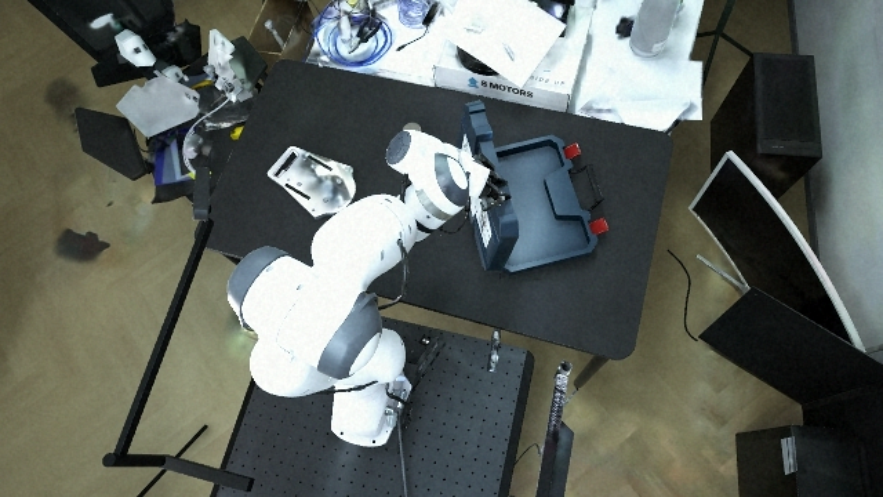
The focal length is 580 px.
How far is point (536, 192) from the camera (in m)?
1.66
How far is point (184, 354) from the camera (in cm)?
237.4
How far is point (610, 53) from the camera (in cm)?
184.3
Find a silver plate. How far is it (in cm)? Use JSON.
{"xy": [331, 188], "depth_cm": 171.4}
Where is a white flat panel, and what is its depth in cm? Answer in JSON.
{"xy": [508, 37], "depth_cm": 166.0}
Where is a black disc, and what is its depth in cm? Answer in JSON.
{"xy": [471, 65], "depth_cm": 171.0}
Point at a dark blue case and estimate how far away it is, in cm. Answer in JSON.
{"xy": [548, 193], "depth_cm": 163.0}
